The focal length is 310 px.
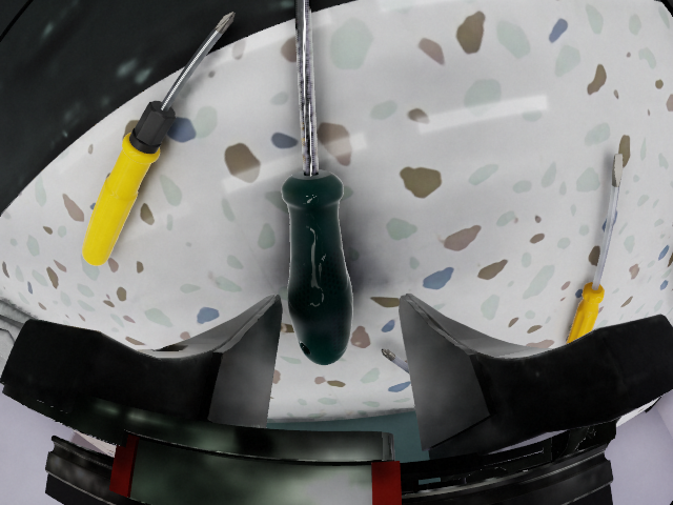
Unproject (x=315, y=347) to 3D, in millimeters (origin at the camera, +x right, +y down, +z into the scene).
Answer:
(-10, 45, 145)

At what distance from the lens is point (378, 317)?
0.575ft

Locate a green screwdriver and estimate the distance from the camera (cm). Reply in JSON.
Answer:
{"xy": [325, 271], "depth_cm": 12.7}

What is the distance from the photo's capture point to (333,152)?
125mm

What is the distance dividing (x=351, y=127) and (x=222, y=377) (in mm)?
101

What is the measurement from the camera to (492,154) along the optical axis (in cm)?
12.4

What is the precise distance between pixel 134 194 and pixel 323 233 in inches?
3.51

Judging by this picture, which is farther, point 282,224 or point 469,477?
point 469,477

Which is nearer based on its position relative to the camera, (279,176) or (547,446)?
(279,176)

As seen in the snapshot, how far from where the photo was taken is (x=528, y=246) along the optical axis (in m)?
0.151

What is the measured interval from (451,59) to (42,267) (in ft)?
0.912

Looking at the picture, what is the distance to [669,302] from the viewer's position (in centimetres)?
18.9

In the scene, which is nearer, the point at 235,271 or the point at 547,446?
the point at 235,271

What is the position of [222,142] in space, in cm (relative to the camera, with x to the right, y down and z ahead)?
(-4.8, -4.6, 12.1)

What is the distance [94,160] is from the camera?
120 mm

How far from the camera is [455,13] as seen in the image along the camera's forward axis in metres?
0.092

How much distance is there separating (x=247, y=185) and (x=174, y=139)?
1.58 inches

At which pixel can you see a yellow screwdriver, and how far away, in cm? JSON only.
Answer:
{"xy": [590, 291], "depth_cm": 15.7}

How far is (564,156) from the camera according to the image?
12.2 centimetres
